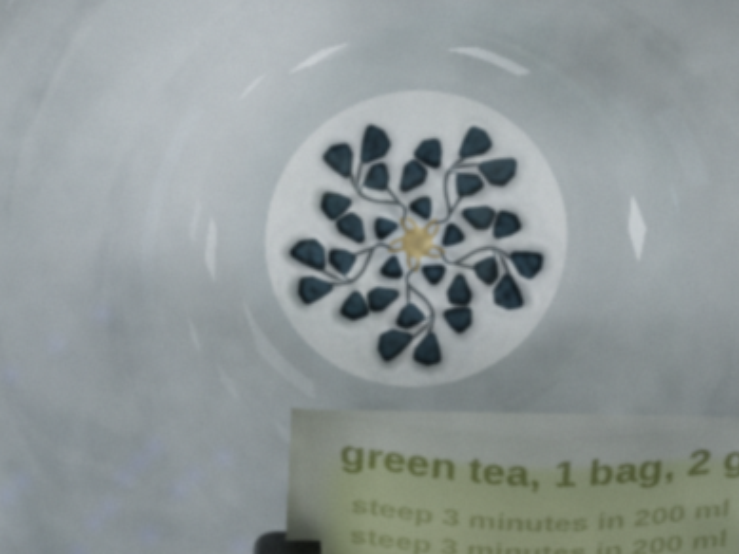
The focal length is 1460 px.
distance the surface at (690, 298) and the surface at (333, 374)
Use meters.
0.061
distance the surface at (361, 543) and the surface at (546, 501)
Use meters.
0.020
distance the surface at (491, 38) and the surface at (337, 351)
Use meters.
0.058
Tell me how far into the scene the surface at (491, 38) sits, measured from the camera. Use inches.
9.2
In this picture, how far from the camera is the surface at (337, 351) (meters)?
0.248
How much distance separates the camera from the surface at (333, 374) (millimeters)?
248
